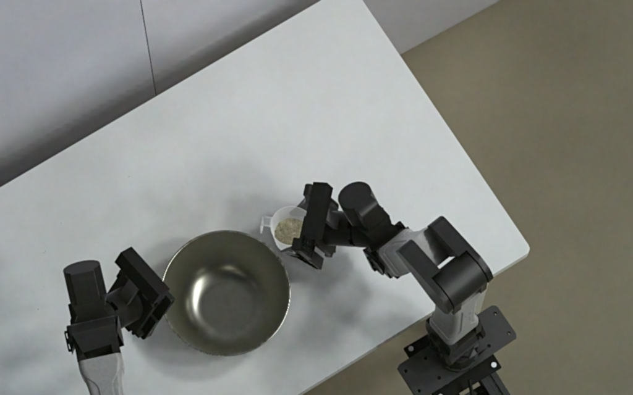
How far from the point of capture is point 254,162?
4283mm

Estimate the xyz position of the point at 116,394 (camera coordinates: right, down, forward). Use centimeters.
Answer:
(-29.5, 29.0, 369.0)

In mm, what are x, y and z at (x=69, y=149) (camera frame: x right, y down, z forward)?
(-423, -82, 4287)

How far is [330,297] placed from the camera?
13.833 ft

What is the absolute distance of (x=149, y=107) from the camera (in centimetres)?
431.0

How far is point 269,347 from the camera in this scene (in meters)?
4.19

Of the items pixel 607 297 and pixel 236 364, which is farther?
pixel 607 297

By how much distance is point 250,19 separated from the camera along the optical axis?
4391 mm

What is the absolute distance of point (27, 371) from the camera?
417.5cm

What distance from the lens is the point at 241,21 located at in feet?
14.35

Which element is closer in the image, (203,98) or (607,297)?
(203,98)

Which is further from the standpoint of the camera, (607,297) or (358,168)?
(607,297)

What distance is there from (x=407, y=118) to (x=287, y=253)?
32.9cm

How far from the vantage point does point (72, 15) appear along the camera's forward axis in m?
3.93

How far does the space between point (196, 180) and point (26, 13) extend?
0.57 metres

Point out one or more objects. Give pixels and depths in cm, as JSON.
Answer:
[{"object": "metal container", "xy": [251, 286], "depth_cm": 421.8}]

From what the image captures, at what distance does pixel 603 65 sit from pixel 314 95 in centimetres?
101.1

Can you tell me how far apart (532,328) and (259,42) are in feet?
3.20
